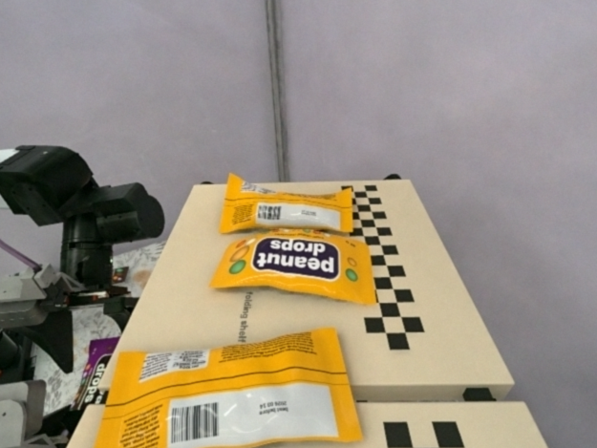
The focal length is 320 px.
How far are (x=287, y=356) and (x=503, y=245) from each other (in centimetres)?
39.6

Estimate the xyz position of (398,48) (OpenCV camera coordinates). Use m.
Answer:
(0.158, -0.277, 0.509)

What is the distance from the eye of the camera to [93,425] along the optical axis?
0.588 ft

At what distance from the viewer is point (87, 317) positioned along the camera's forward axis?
77.2 cm

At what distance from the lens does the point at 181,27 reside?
75.7 cm

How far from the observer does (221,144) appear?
37.65 inches

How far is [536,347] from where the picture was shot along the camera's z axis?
45.0 centimetres

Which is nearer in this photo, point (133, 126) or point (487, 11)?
point (487, 11)

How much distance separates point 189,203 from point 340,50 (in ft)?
1.59

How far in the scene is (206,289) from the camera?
251 millimetres

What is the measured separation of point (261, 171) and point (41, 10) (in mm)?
626

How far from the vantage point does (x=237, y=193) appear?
31.5 centimetres

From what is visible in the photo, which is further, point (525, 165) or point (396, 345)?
point (525, 165)

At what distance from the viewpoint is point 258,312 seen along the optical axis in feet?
0.76

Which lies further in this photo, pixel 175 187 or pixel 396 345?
pixel 175 187

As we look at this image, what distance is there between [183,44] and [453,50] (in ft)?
2.06

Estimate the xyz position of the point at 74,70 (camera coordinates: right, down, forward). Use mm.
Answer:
(-492, -337, 712)
